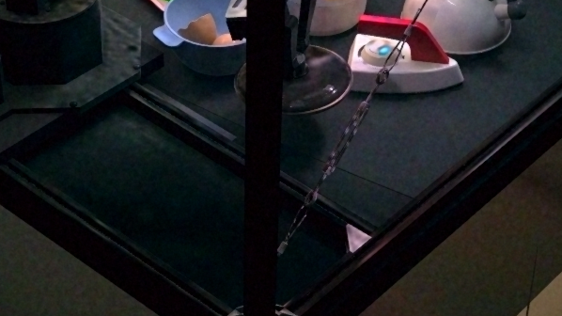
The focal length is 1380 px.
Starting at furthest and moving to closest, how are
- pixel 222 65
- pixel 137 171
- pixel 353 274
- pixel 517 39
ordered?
pixel 517 39
pixel 222 65
pixel 137 171
pixel 353 274

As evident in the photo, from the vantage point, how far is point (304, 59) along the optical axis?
1388 mm

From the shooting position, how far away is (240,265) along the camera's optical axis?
50.39 inches

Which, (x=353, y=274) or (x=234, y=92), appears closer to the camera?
(x=353, y=274)

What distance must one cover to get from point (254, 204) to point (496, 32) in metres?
0.54

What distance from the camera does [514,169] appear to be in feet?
4.68

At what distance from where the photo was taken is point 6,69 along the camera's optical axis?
55.34 inches

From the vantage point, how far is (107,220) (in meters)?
1.32

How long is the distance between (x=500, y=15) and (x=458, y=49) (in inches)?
2.33

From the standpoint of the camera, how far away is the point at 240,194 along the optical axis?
4.446ft

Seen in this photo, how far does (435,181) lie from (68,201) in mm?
355

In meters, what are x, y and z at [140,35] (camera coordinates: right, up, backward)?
(-0.151, 0.132, -1.487)

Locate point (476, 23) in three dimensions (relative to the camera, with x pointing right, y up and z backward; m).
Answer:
(0.214, 0.147, -1.505)

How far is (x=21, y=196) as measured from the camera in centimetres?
134.1

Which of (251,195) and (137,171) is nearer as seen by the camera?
(251,195)

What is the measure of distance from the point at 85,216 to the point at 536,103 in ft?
1.60

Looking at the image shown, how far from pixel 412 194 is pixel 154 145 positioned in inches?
10.52

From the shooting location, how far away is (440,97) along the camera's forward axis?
1.48 meters

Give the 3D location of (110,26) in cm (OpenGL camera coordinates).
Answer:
(-18.5, 14.2, -149.8)

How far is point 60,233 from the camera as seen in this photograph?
1322mm

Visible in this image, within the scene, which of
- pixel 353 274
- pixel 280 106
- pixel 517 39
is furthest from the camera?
pixel 517 39

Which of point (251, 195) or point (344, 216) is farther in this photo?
point (344, 216)

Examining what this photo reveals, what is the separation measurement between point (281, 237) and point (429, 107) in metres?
0.26
